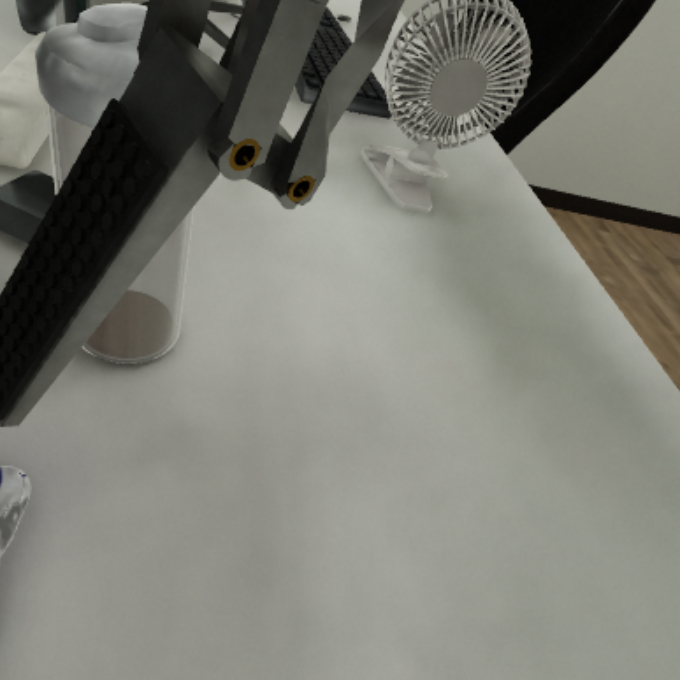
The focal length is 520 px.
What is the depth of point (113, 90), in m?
0.206
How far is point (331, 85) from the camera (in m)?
0.089
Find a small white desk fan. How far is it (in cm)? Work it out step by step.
Position in the image: (433, 79)
Edge pixels: (390, 50), (489, 133)
Apparent size = sqrt((489 - 390)^2 + (133 - 50)^2) = 129 px
Real size ≈ 13.2 cm
Distance from the camera = focal length * real size / apparent size = 520 * 13.2 / 129 = 53.2 cm
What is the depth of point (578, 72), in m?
0.781
